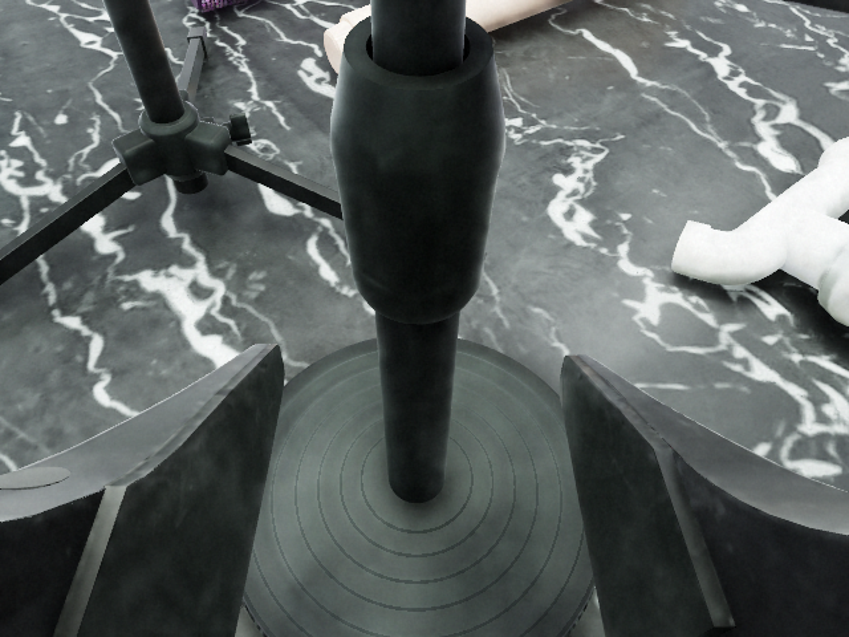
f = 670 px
What is the fingertip distance to the white plastic pipe fitting at (789, 227), in centimeters? Round it. Spell it out.
Seventeen centimetres
gripper pushed 15 centimetres where it points... still short of point (576, 303)?
No
Relative to my fingertips, how far to the side is point (722, 406), in centimeters? Round it. Spell it out.
Ten centimetres to the right
What is the current distance between the fingertips and point (563, 56), in centimeters? Round it. Spell it out.
Twenty-six centimetres
Does the end effector need a leftward or rightward shift to align with point (576, 303)?
Right
Question for the scene: gripper goes 7 centimetres ahead in its facing direction — is point (722, 406) still beyond it?
No
